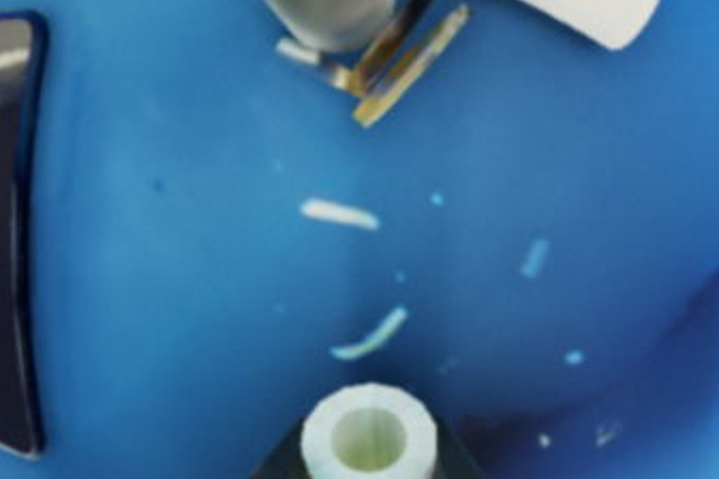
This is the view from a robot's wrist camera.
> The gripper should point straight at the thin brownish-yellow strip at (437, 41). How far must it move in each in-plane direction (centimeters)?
Right 1.5 cm, up 8.4 cm.
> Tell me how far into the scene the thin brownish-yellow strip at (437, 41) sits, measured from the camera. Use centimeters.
10.3 cm.
